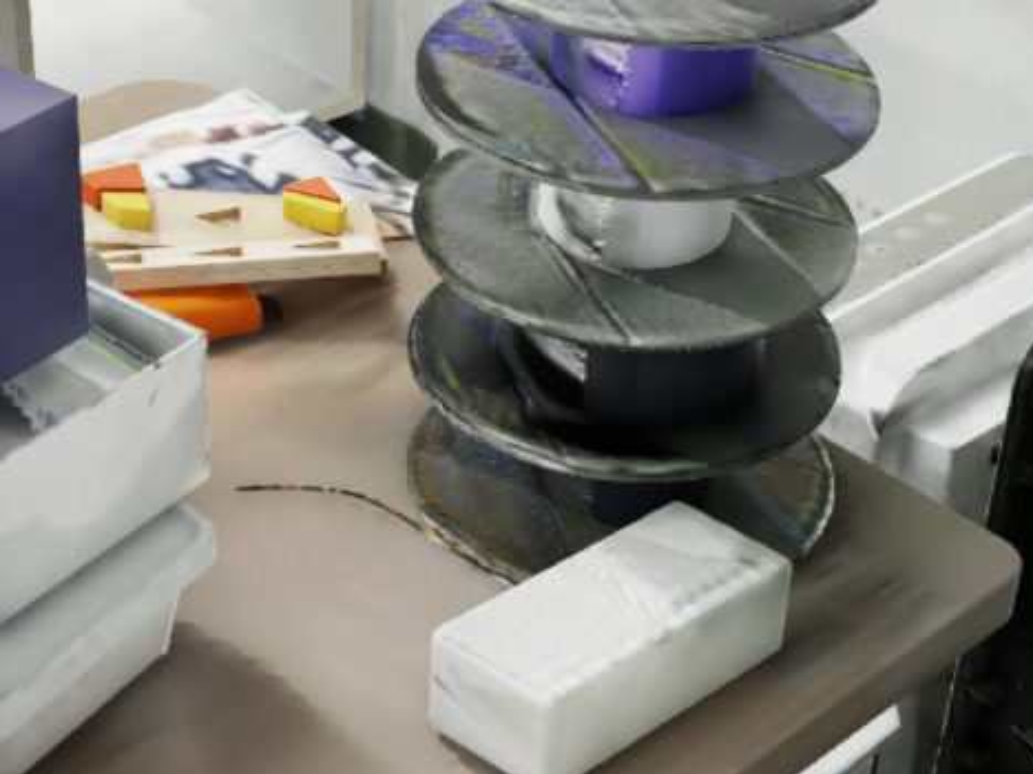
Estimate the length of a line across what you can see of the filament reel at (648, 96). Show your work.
True span: about 20.0 cm
Endpoints: (423, 96), (879, 96)
Apparent span = 879 - 423 = 456 px
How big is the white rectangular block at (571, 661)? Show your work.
True span: about 15.7 cm
Endpoints: (451, 738), (758, 544)
Apparent span = sqrt((758 - 451)^2 + (738 - 544)^2) = 363 px
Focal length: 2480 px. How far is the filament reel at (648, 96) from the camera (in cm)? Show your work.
Depth = focal length * true span / apparent span = 2480 * 20.0 / 456 = 108.8 cm
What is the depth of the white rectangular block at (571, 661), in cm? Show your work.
Depth = focal length * true span / apparent span = 2480 * 15.7 / 363 = 107.3 cm
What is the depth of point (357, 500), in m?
1.16
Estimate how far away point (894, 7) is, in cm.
236.7
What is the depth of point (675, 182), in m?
1.01
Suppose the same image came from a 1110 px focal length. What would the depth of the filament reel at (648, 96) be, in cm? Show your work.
Depth = focal length * true span / apparent span = 1110 * 20.0 / 456 = 48.7 cm
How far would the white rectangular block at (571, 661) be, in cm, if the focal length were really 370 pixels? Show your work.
Depth = focal length * true span / apparent span = 370 * 15.7 / 363 = 16.0 cm
